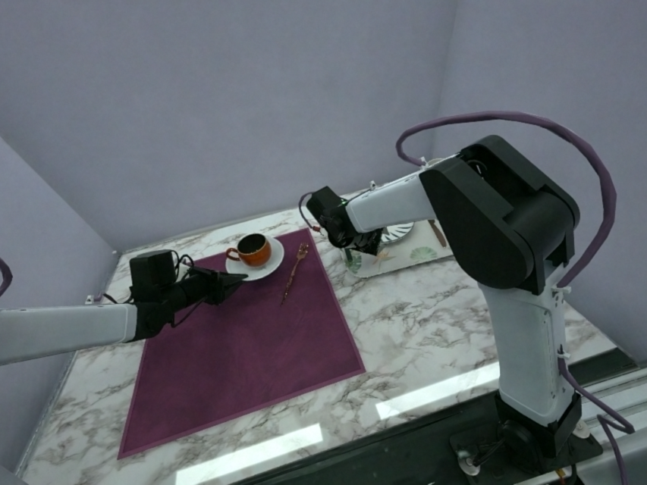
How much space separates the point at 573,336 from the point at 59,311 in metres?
0.825

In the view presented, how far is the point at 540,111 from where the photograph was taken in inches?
21.94

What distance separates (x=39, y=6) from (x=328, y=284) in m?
0.851

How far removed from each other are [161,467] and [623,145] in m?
0.953

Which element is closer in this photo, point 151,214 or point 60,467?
point 60,467

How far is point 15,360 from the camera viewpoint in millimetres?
249

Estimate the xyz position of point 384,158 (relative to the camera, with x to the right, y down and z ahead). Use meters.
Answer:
(0.212, -0.302, 0.928)

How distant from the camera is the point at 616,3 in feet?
1.336

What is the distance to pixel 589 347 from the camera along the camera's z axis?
19.66 inches

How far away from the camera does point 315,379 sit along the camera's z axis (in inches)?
20.25

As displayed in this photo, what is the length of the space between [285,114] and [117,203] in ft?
1.966

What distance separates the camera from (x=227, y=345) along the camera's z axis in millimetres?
590

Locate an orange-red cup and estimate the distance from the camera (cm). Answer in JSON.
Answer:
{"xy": [259, 248], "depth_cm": 68.6}

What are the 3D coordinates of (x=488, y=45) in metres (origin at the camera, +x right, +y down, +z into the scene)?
(0.393, -0.474, 0.632)

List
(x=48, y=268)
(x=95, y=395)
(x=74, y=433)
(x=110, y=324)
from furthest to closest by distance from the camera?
(x=48, y=268) → (x=95, y=395) → (x=74, y=433) → (x=110, y=324)

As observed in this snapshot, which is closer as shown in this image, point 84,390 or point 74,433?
point 74,433

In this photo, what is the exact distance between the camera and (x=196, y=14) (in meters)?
0.576

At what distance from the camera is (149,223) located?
0.871 meters
